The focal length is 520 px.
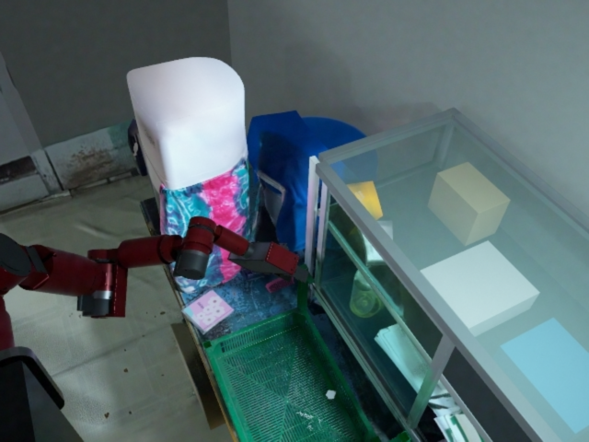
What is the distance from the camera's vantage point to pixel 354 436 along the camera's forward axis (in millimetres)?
1248

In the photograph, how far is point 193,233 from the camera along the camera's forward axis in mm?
1036

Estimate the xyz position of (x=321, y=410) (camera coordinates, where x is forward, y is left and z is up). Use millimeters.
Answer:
(1289, -68, -471)

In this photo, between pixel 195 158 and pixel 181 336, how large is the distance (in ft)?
3.466

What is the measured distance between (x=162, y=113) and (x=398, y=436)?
84.4cm

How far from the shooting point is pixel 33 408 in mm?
644

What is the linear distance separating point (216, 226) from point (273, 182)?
1.128ft

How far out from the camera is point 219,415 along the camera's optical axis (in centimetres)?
200.8

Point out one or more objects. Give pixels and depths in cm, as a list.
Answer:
- white appliance (178, 107): 111.8 cm
- pink picture case (204, 308): 147.9 cm
- green tray (226, 389): 126.3 cm

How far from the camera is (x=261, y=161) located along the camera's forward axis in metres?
1.432

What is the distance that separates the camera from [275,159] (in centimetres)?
139.9

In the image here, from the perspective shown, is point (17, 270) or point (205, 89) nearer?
point (17, 270)

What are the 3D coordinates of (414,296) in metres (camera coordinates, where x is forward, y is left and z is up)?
(0.930, -0.216, -0.136)

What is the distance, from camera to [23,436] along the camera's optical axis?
0.605 metres

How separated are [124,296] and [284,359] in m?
0.471

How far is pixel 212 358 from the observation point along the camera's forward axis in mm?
1315

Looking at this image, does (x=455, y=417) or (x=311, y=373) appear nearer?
(x=455, y=417)

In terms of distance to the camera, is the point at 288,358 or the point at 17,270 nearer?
the point at 17,270
